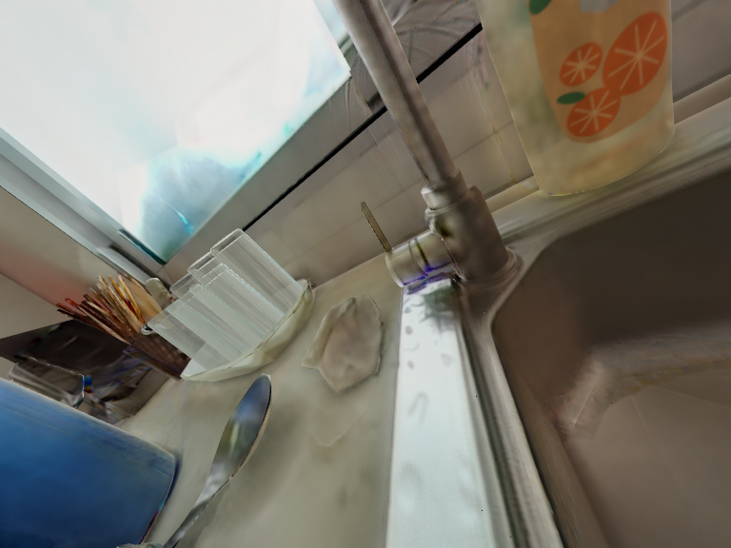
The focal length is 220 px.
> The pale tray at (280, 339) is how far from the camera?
I'd estimate 308 millimetres.
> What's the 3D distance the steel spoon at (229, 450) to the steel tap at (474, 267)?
Close to 254 millimetres.
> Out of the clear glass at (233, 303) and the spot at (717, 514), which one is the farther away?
The clear glass at (233, 303) sits farther back.
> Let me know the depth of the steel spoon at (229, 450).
188 millimetres or so.
